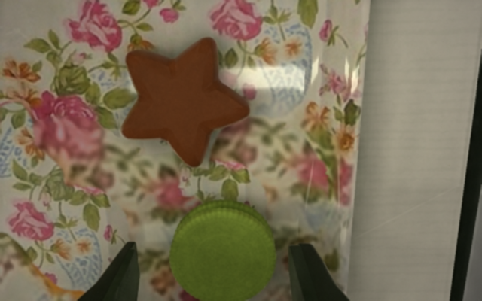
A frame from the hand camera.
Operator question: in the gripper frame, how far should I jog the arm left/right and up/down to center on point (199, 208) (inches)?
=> It's 0.3 in to the left and 0.8 in up in the gripper's frame.
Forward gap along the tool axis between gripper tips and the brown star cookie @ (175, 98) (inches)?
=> 0.4 in in the pointing direction.
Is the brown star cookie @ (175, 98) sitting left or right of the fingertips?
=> The brown star cookie @ (175, 98)? left.
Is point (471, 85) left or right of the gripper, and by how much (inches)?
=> 4.0 in to the right or so.
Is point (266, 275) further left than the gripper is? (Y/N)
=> N
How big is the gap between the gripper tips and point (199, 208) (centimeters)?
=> It measures 2.8 cm.
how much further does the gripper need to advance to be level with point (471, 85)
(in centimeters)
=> 2.5 cm along the approach axis.
